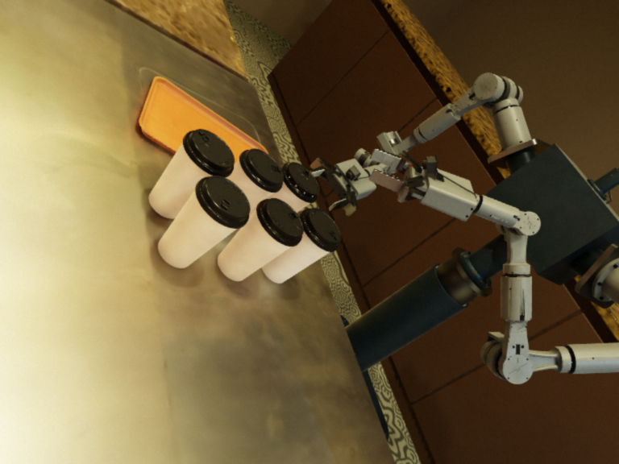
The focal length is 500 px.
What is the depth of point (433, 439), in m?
2.21
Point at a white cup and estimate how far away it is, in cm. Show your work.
Location: (204, 230)
Endpoints: (174, 220), (207, 251)
Size in the image = √((207 − 174)² + (251 − 220)²) = 45 px
Physical size ≈ 6.7 cm
Distance = focal length × physical size ÷ size in the image = 500 × 6.7 ÷ 45 = 74.4 cm
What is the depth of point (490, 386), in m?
2.09
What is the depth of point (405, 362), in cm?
239.3
